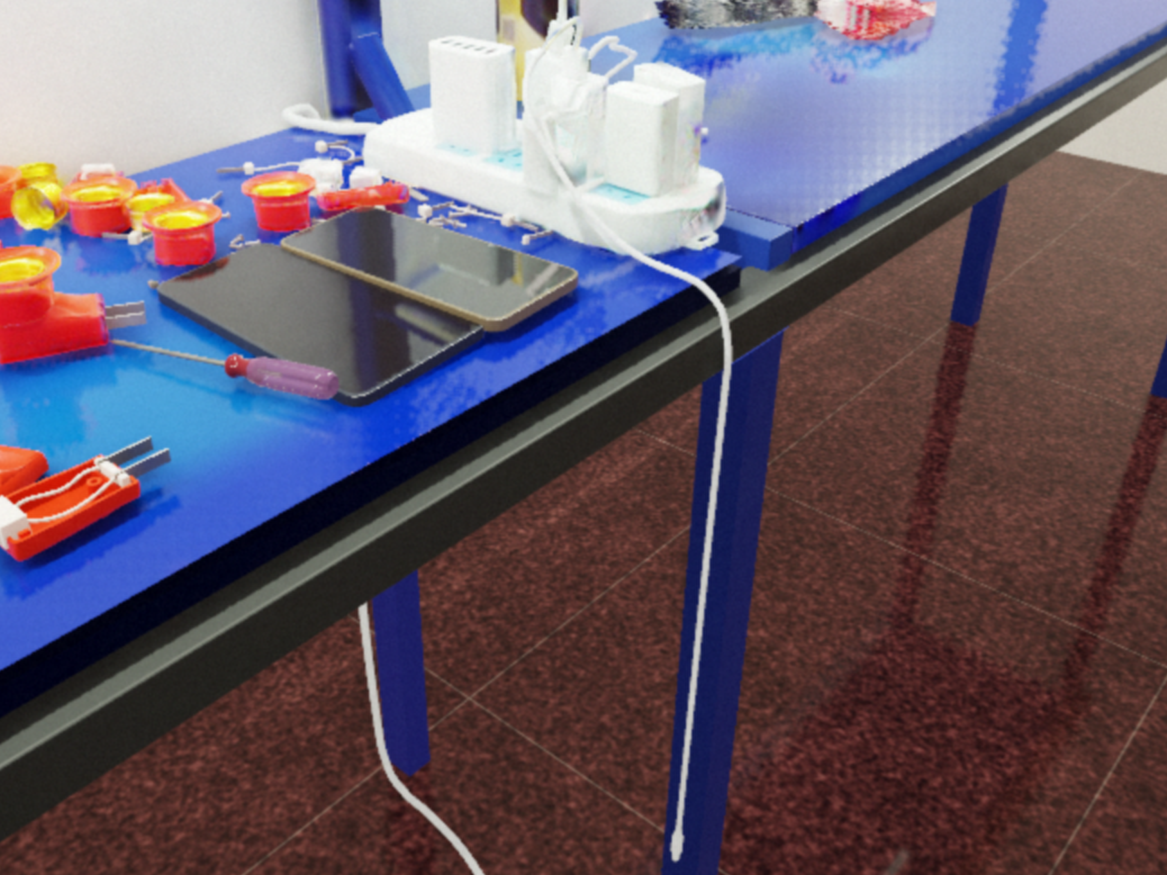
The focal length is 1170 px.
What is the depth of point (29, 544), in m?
0.425
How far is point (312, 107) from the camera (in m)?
0.893
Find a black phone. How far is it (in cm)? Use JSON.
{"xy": [238, 297], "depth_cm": 60.0}
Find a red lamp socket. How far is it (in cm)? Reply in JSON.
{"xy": [276, 207], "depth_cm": 68.4}
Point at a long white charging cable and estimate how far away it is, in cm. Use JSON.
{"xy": [676, 850], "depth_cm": 84.1}
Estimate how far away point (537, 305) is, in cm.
59.1
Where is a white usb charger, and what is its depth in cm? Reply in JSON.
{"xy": [460, 108], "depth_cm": 73.5}
